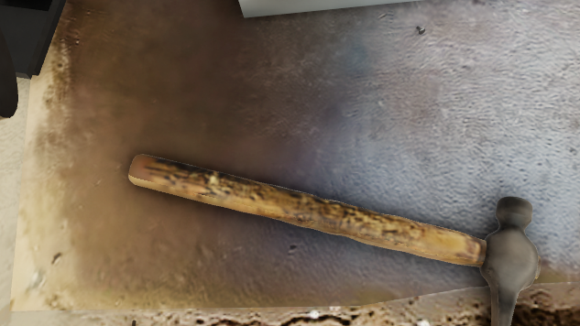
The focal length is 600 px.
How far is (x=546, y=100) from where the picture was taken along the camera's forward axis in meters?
0.504

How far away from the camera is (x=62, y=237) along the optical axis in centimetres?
46.8

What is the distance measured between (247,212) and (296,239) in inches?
1.68

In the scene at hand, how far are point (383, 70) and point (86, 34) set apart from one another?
0.271 metres

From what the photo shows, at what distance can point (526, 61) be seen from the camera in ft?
1.692

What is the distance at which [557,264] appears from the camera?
0.462m

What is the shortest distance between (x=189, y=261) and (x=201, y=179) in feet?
0.210

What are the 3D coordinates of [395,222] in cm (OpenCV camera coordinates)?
(7.5, 4.3, 44.6)

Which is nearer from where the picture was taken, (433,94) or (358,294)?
(358,294)

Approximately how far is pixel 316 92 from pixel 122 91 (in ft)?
0.558

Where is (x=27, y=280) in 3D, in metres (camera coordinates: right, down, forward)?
(-0.208, 0.094, 0.457)

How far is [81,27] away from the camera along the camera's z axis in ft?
1.746

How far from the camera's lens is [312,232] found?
46.9cm

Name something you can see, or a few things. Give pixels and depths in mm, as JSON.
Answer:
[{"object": "hammer", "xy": [498, 255], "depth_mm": 433}]

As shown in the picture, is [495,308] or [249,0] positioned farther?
[249,0]

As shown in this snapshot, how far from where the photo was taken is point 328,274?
0.459 metres

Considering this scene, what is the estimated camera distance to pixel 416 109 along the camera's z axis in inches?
19.78

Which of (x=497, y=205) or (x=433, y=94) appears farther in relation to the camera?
(x=433, y=94)
